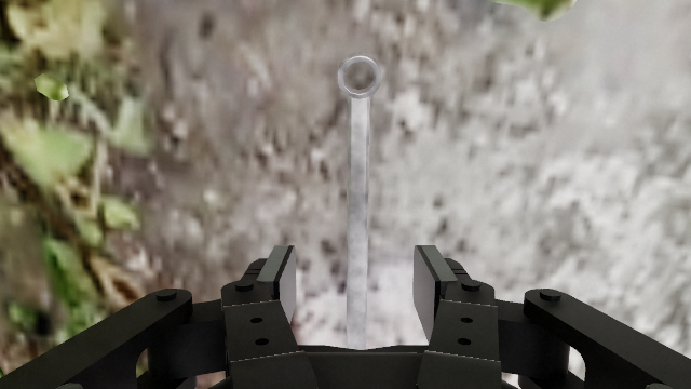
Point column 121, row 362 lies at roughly 3.8 inches from the camera.
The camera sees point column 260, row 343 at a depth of 3.5 inches.
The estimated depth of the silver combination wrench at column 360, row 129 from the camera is 7.2 inches.
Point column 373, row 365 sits 3.5 inches from the camera.
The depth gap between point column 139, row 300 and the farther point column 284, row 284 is 1.0 inches.
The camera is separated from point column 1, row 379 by 3.3 inches.
